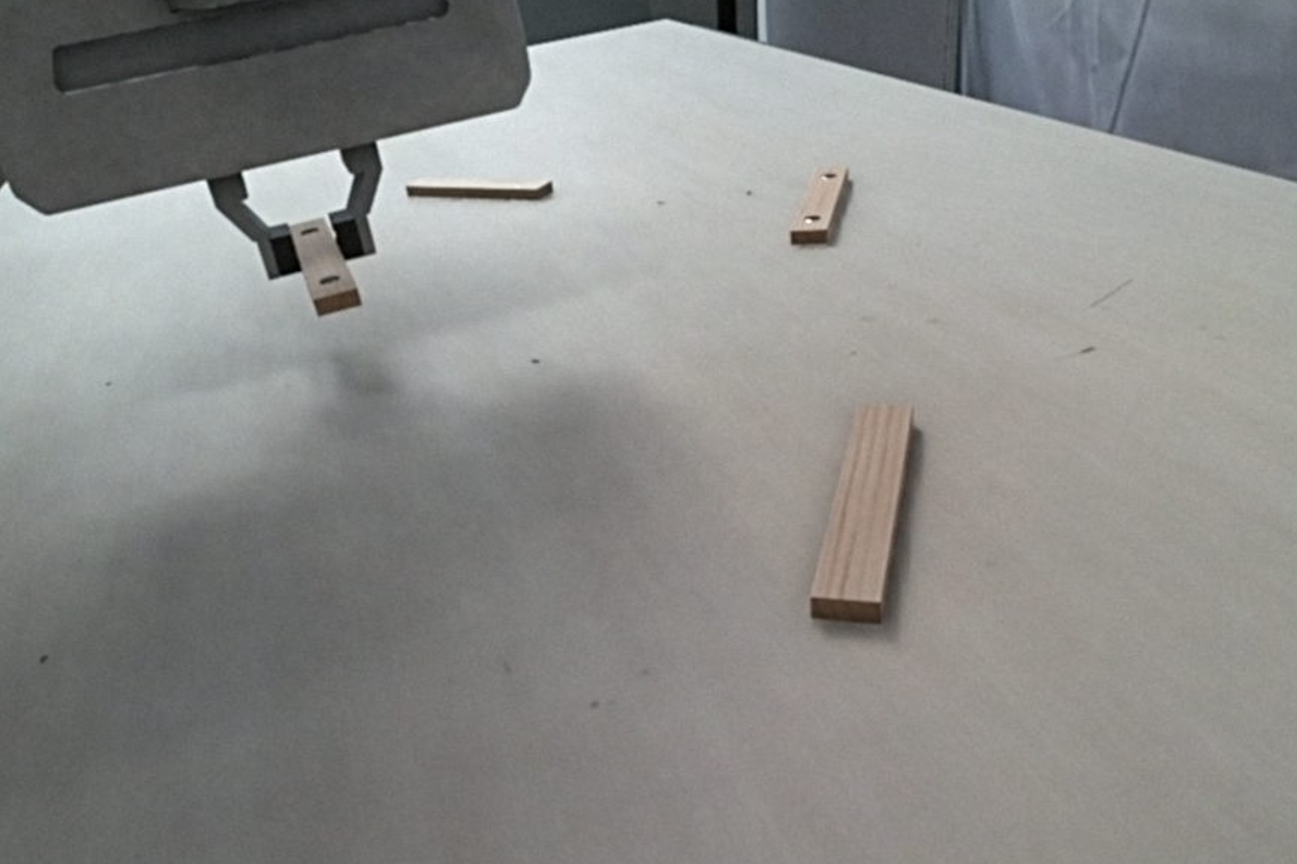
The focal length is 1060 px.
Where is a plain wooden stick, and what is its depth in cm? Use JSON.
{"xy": [882, 458], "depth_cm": 32.0}
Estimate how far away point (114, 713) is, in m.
0.28
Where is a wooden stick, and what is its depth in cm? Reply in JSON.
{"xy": [327, 282], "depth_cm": 41.5}
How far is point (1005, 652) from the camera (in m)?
0.25
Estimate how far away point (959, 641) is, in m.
0.26
